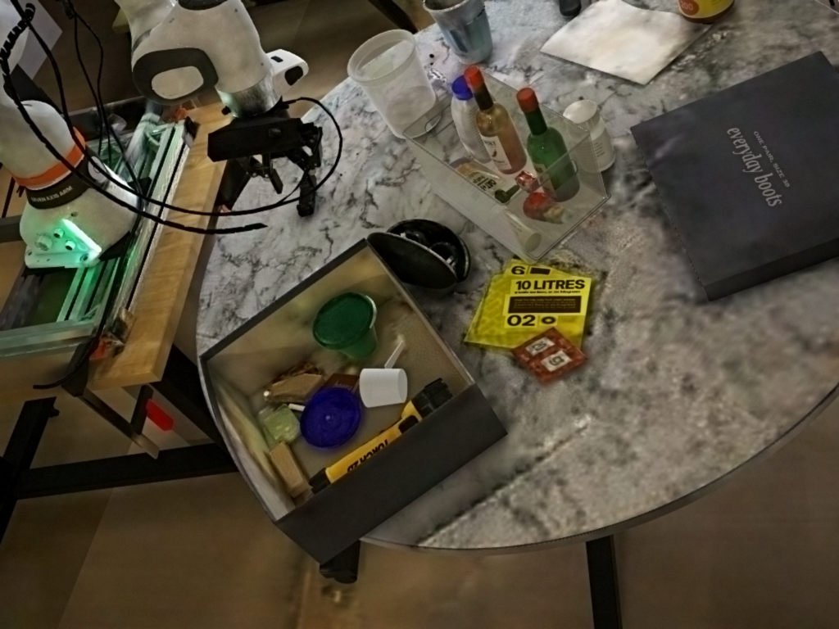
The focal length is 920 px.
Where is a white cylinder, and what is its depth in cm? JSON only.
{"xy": [384, 382], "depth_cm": 115.7}
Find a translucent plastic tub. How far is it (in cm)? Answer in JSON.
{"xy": [375, 65], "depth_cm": 149.6}
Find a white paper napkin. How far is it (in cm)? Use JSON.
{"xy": [602, 27], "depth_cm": 148.3}
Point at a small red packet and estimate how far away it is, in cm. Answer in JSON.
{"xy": [550, 346], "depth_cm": 113.3}
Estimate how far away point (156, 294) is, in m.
1.43
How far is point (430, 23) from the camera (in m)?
3.06
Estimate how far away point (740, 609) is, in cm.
157.5
